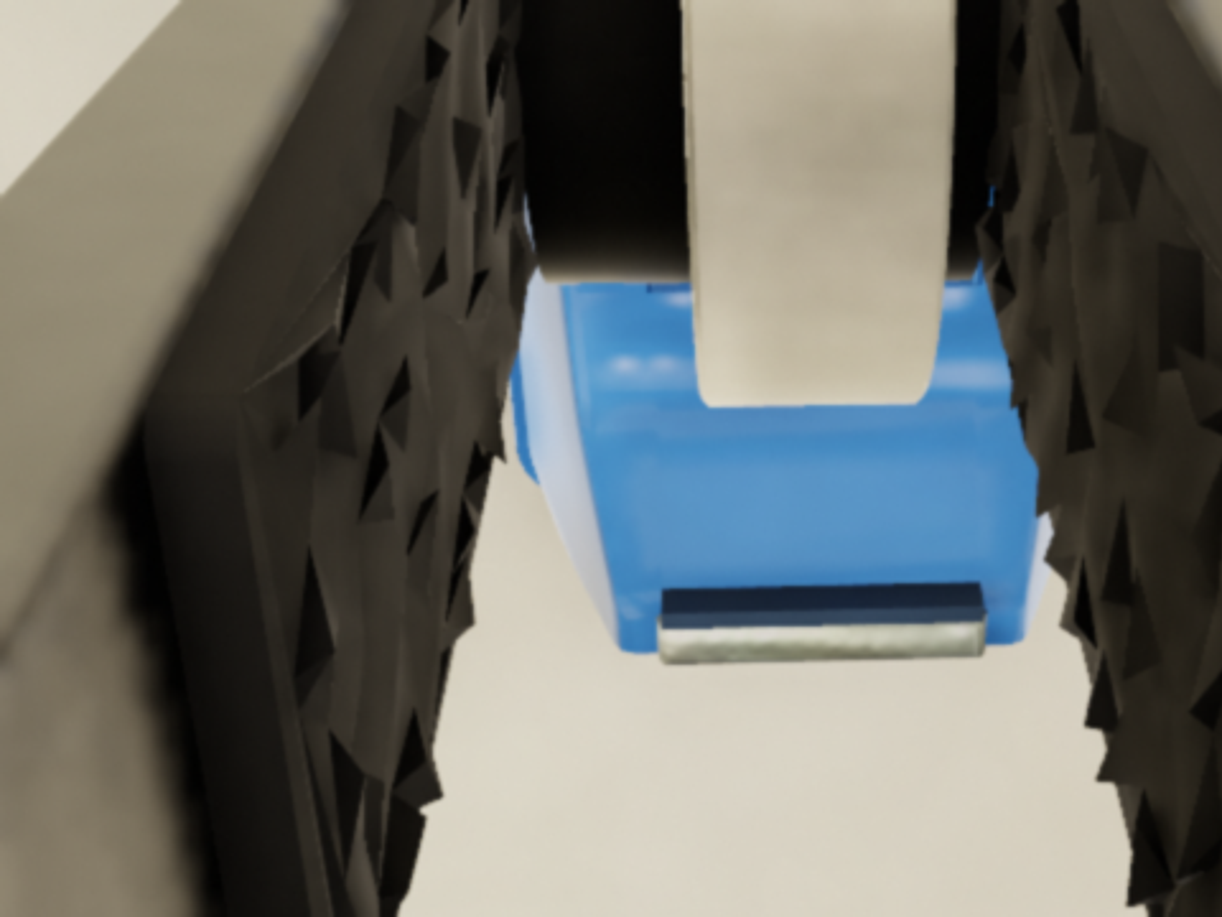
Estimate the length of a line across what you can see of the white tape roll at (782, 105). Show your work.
Physical size ≈ 1.2 cm
Opposite edges: (687, 203), (949, 203)
Size in pixels = 949 − 687 = 262 px
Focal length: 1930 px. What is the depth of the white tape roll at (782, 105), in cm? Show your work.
Depth = focal length × physical size / size in pixels = 1930 × 1.2 / 262 = 8.8 cm
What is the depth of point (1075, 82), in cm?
6.9
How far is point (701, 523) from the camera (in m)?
0.146
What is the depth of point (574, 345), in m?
0.146
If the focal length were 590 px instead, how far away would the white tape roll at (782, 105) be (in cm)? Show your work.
Depth = focal length × physical size / size in pixels = 590 × 1.2 / 262 = 2.7 cm
